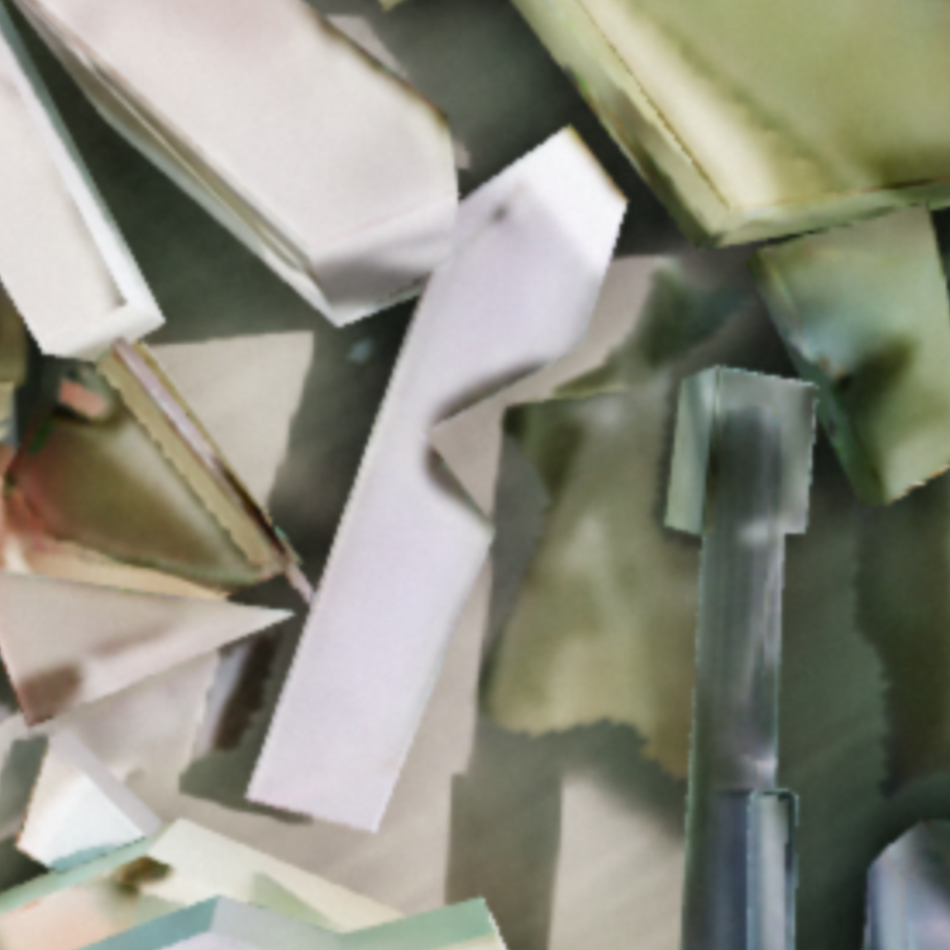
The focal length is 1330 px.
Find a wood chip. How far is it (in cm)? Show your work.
Position in the image: (893, 425)
Edge pixels: (836, 227), (914, 488)
Size in pixels = sqrt((914 - 836)**2 + (488 - 227)**2) = 272 px
Real size ~ 3.6 cm
Depth = focal length * real size / size in pixels = 1330 * 3.6 / 272 = 17.6 cm
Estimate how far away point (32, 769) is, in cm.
19.1
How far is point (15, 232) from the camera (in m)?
0.129
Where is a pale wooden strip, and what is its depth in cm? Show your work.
Position in the image: (518, 273)
Edge pixels: (323, 818), (571, 124)
Size in pixels = sqrt((571 - 323)**2 + (818 - 124)**2) = 737 px
Real size ~ 9.5 cm
Depth = focal length * real size / size in pixels = 1330 * 9.5 / 737 = 17.1 cm
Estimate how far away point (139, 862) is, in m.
0.170
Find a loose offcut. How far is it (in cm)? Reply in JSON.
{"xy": [235, 46], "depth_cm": 13.1}
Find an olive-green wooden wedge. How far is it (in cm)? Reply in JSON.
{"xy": [831, 56], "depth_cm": 16.7}
